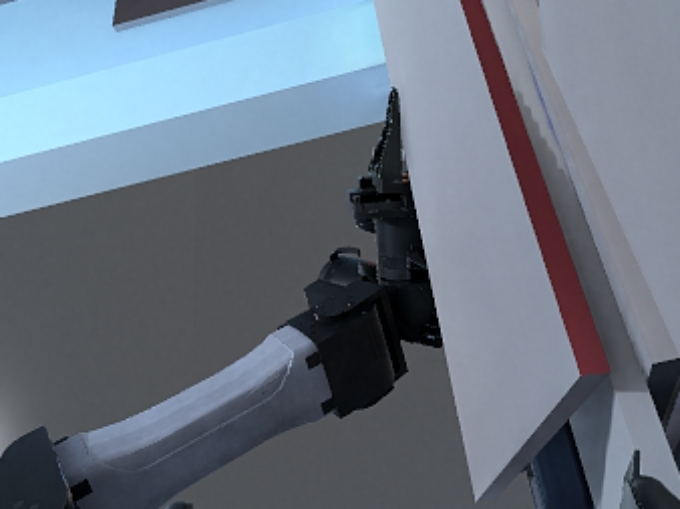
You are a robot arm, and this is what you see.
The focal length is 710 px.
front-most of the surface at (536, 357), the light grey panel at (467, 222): The surface at (536, 357)
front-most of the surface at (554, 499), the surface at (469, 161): The surface at (469, 161)
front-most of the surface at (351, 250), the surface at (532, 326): The surface at (532, 326)
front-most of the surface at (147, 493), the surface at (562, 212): The surface at (562, 212)
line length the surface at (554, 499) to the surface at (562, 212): 43 cm
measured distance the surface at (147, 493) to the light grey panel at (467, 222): 28 cm
